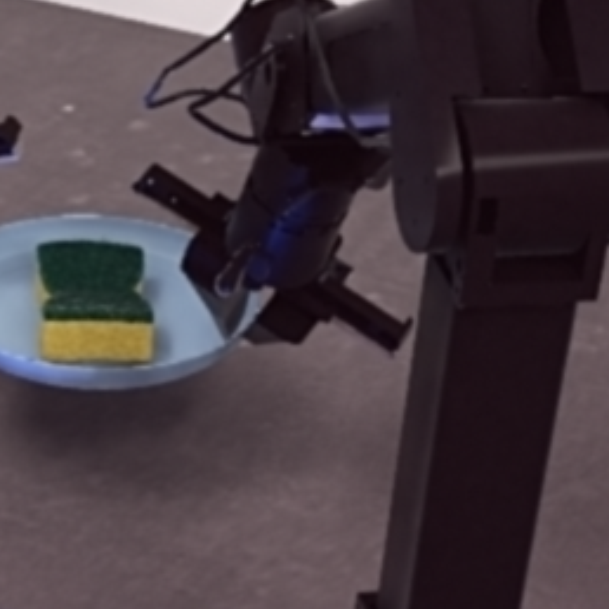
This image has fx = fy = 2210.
the spot at pixel (x=331, y=121) distance to camera = 1.05 metres.
distance camera to the spot at pixel (x=90, y=546) = 1.28 metres.
more distant of the spot at pixel (x=230, y=520) / the spot at pixel (x=3, y=204) = The spot at pixel (x=3, y=204).
camera-to-spot at pixel (x=572, y=300) distance = 0.86 metres.
Euclidean the spot at pixel (x=3, y=204)–the spot at pixel (x=522, y=336) = 0.84 metres.
